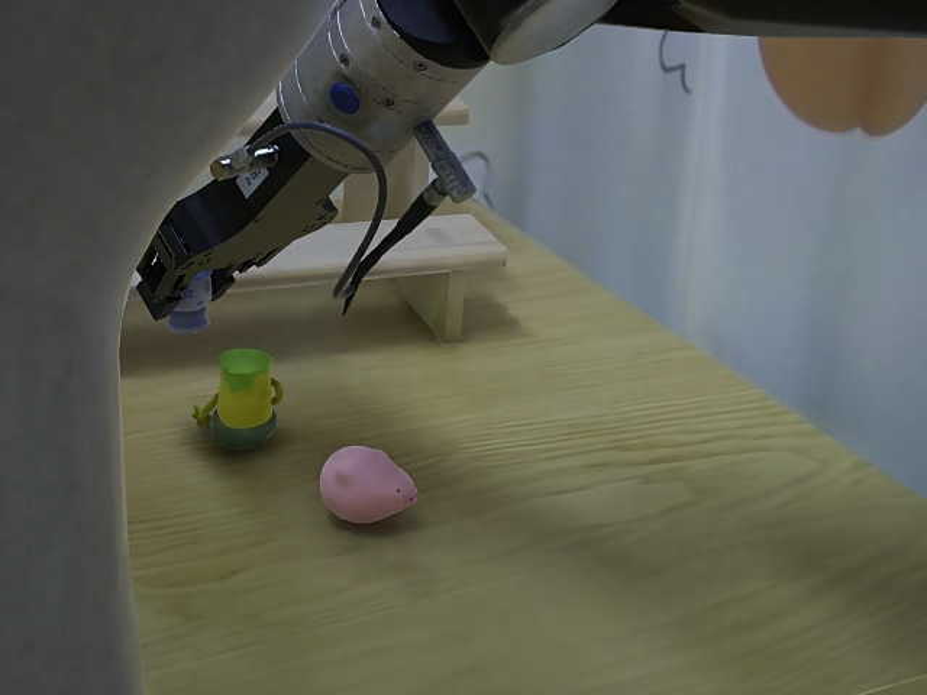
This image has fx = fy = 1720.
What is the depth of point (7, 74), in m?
0.270
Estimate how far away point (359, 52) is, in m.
0.628
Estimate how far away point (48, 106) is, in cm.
27.9
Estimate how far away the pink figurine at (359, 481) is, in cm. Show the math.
Actual span ≈ 3.6 cm
Edges: (331, 454), (391, 513)
Span in pixels = √((391 − 331)² + (513 − 454)²) = 84 px
Distance = focal length × actual span ÷ span in pixels = 1720 × 3.6 ÷ 84 = 73.7 cm
